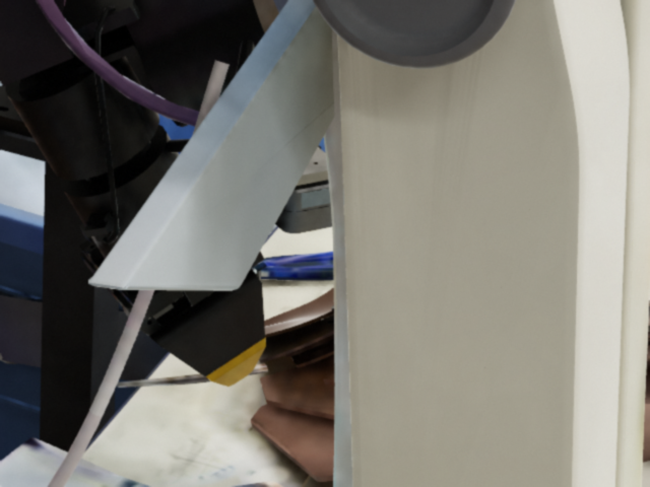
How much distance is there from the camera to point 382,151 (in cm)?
77.3

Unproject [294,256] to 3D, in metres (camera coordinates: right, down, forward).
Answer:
(-0.019, 0.008, 1.240)

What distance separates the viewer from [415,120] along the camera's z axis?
30.00 inches

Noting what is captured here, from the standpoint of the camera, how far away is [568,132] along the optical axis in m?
0.743

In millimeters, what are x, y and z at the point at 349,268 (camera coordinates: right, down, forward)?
(10, 10, 802)

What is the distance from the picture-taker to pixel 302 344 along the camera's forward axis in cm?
108.7

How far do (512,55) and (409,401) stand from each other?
0.158 metres

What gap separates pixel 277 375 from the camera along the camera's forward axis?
1116 mm

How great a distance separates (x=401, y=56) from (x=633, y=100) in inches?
5.46

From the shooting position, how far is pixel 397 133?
0.767 metres

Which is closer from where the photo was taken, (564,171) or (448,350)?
(564,171)

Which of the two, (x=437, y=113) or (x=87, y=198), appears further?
(x=87, y=198)

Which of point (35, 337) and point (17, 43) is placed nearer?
point (17, 43)

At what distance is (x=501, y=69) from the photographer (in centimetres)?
74.1

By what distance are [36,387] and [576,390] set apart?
99.5 cm

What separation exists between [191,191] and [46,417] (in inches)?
33.35

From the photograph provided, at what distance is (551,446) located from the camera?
80.5 centimetres
